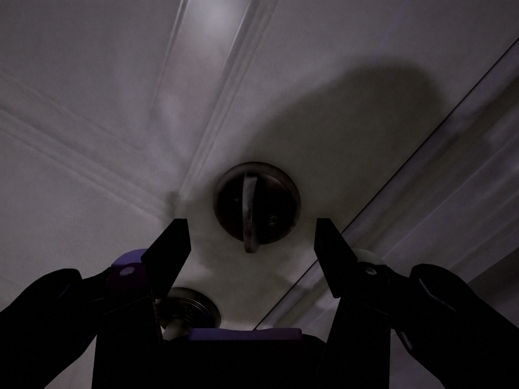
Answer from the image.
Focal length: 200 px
lateral delta fingertips to point (x=311, y=14)
[centimeters] Round it. Answer in a sentence. The sideways correction needed to align the end effector with point (x=311, y=14) is 3 centimetres right.
lateral delta fingertips to point (x=372, y=12)
[centimeters] Round it. Answer in a sentence. The sideways correction needed to align the end effector with point (x=372, y=12) is 6 centimetres right.
lateral delta fingertips to point (x=164, y=39)
[centimeters] Round it. Answer in a sentence. The sideways correction needed to align the end effector with point (x=164, y=39) is 5 centimetres left.
For the hand to aim right at point (x=311, y=14), up or down according to its camera? Answer in a sentence. In the camera picture, the jaws need to travel toward point (x=311, y=14) by going up.
